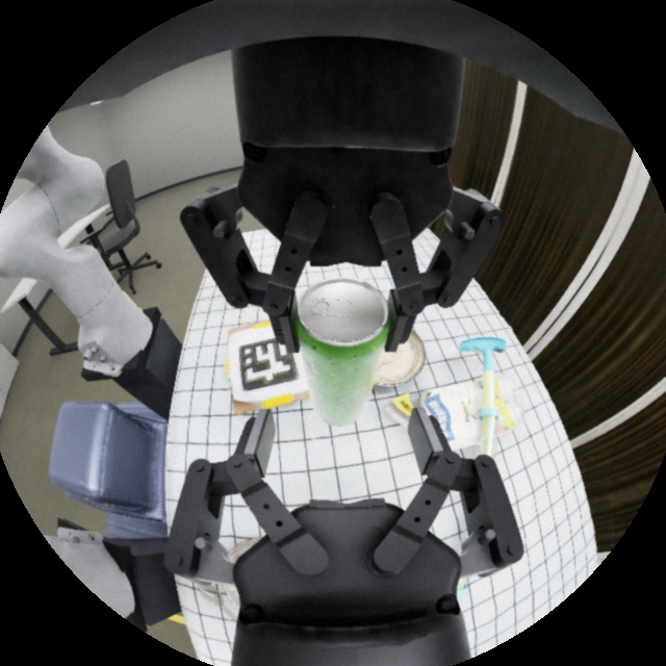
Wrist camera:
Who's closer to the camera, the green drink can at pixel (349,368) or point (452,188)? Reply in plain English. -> The green drink can at pixel (349,368) and point (452,188) differ in depth, and the closer of them is point (452,188).
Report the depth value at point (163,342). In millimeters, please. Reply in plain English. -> Judging by eye, point (163,342) is 469 millimetres from the camera.
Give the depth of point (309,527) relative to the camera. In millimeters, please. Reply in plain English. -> Measured from the camera, point (309,527) is 71 millimetres away.
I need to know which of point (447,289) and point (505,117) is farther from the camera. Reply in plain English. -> When point (447,289) and point (505,117) are compared by camera distance, the farther is point (505,117).
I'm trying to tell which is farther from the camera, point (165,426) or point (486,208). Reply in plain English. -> Comparing point (486,208) and point (165,426), the more distant object is point (165,426).
